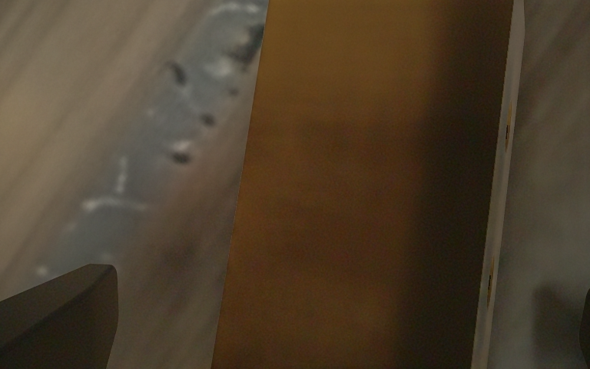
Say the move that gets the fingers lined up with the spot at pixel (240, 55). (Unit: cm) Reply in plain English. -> Shift it 2 cm left and 3 cm up.
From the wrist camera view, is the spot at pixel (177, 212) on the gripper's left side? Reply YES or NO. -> YES
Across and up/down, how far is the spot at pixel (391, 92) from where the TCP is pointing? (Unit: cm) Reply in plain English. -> Roughly 1 cm right and 3 cm up.
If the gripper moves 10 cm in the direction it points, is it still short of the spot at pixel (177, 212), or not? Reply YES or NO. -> NO
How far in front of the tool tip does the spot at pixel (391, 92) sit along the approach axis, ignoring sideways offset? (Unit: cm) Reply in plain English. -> 1 cm or so.
